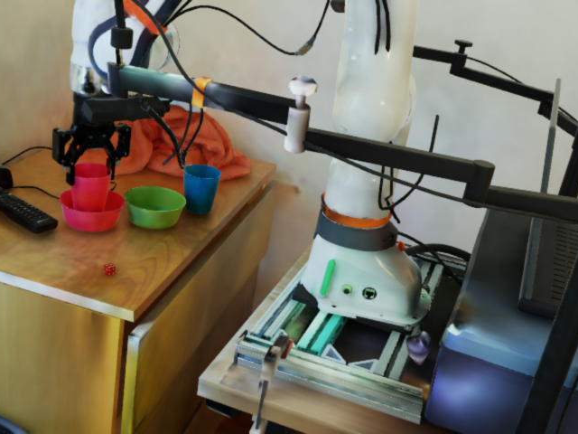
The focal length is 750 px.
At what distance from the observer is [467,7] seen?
169.2 cm

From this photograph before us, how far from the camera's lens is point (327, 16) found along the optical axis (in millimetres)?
1785

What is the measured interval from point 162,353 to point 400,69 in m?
0.64

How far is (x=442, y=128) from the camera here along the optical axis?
1.80 m

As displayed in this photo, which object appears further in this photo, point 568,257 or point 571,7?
point 571,7

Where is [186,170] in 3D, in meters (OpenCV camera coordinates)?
(-0.209, -0.095, 1.532)

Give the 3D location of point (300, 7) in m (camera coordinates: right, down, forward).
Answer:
(0.027, -0.498, 1.795)

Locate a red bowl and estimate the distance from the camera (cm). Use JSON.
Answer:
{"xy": [67, 204], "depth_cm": 142.2}

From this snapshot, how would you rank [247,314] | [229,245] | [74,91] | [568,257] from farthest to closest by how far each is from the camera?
1. [247,314]
2. [229,245]
3. [74,91]
4. [568,257]

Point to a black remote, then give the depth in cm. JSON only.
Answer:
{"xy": [24, 215], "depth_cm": 134.8}

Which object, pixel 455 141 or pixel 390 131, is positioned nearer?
pixel 390 131

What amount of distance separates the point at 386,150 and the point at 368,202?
1.254ft

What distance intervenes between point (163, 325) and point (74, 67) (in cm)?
46.3

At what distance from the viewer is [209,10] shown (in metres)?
1.86

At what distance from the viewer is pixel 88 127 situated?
131.9 centimetres

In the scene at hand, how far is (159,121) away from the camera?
1202 millimetres

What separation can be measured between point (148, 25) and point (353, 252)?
0.48 meters

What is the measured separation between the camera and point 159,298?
64.08 inches

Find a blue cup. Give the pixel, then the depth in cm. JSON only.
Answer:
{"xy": [202, 191], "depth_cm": 149.7}

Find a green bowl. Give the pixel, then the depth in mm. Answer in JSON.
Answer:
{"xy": [157, 209], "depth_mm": 1511}

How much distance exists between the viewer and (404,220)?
6.268ft
